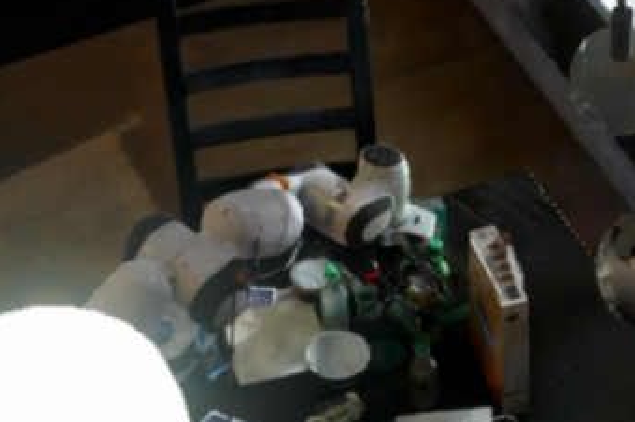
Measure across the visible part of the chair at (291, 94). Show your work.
Physical span ≈ 40.2 cm
Endpoints: (168, 109), (371, 85)
Span in pixels = √((371 − 168)² + (109 − 85)²) = 204 px
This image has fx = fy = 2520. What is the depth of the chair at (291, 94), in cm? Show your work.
Depth = focal length × physical span ÷ span in pixels = 2520 × 40.2 ÷ 204 = 496.6 cm
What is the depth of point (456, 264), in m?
4.563
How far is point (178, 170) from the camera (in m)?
5.024
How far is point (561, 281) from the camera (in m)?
4.682
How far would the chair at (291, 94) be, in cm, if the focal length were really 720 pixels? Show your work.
Depth = focal length × physical span ÷ span in pixels = 720 × 40.2 ÷ 204 = 141.9 cm
